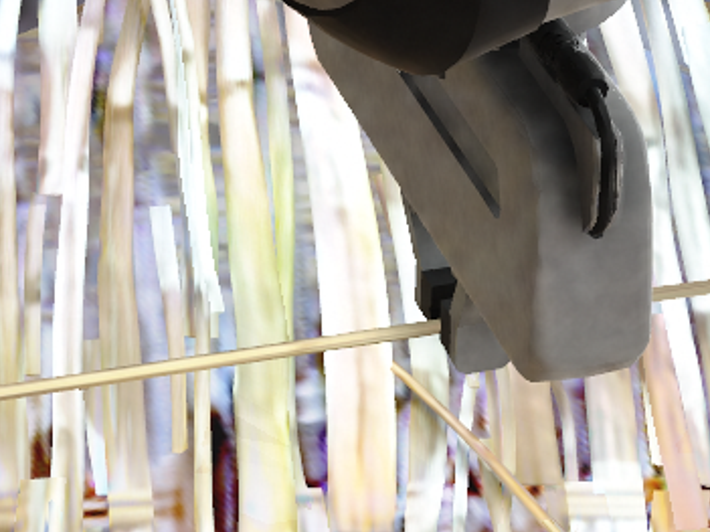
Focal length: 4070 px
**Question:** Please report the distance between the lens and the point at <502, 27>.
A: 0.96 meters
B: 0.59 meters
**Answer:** A

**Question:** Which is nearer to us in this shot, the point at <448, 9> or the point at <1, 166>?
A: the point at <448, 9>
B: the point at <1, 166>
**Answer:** A

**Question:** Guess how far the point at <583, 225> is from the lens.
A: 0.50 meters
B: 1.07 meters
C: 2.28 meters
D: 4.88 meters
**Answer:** B

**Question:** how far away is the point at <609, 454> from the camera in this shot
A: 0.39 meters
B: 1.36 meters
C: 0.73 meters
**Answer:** B

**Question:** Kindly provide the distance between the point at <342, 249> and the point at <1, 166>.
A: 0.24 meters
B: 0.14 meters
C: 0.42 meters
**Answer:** B

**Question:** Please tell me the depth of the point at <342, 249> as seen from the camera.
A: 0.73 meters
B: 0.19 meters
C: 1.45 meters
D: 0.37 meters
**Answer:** C

